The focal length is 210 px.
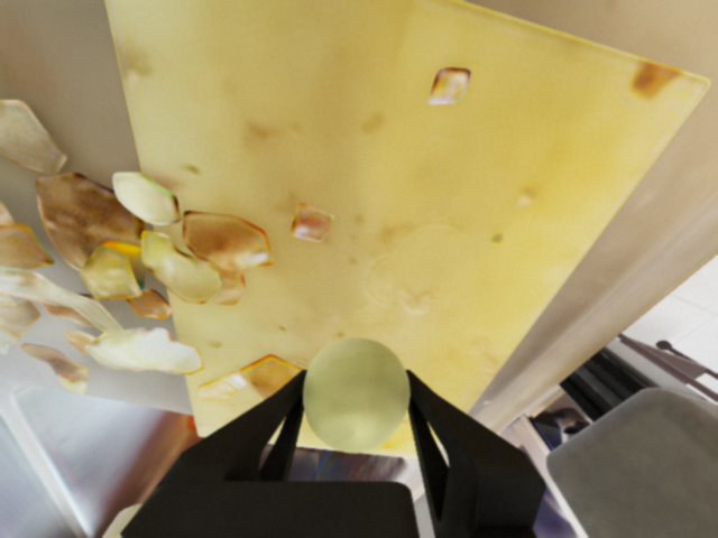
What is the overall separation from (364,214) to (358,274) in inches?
1.64

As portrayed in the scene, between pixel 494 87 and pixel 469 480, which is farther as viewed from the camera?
pixel 494 87

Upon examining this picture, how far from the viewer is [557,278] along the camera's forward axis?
0.494 feet

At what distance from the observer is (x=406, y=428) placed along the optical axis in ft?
0.77

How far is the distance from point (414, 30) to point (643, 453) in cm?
37.8

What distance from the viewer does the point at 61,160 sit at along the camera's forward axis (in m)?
0.12

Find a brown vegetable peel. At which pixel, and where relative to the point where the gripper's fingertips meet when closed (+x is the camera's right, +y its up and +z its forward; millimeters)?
(200, 231), offset (-96, 95, -9)

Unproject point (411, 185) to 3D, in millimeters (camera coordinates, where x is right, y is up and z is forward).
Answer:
(30, 49, 122)

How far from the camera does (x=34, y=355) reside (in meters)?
0.19

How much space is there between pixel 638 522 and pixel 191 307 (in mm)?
423

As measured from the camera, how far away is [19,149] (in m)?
0.12

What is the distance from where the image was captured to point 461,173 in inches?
4.69

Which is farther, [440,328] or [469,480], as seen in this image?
[440,328]

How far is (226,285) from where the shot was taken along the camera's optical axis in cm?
14.9

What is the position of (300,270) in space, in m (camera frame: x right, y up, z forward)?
(-0.041, -0.001, 0.146)

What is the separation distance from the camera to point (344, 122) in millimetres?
108

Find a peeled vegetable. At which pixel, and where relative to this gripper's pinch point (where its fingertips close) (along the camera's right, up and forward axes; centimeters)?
(350, 379), offset (-0.3, 1.5, -3.0)

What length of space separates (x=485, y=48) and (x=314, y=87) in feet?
0.27

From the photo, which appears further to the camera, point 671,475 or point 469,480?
point 671,475
